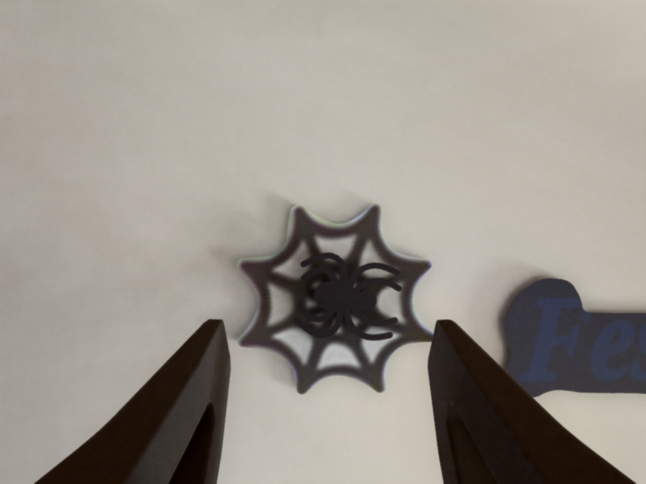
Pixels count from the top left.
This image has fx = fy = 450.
Prompt: Less than 20 centimetres between the lens and pixel (282, 280)? Yes or no?
Response: Yes

Prompt: From pixel (282, 280), how far is pixel (483, 474)?
Response: 8.1 centimetres

Prompt: Pixel (578, 342) or pixel (179, 450): which one is farther away from the camera?
Response: Pixel (578, 342)

Prompt: What's the difference between how far pixel (352, 224) is and how far pixel (491, 469) is from the camera?
Response: 8.1 centimetres

Prompt: Depth reading at pixel (483, 474)?
Response: 7.5 centimetres

Prompt: Pixel (587, 317) — depth?
Response: 13.9 centimetres

